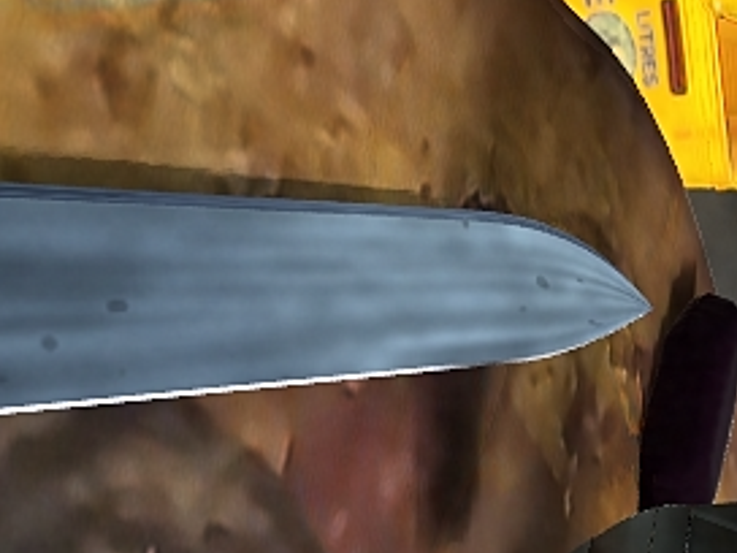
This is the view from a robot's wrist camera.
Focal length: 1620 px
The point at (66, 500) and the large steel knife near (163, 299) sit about 36 mm from each other.
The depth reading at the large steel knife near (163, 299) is 265 mm.
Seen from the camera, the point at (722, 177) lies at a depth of 1946 mm.
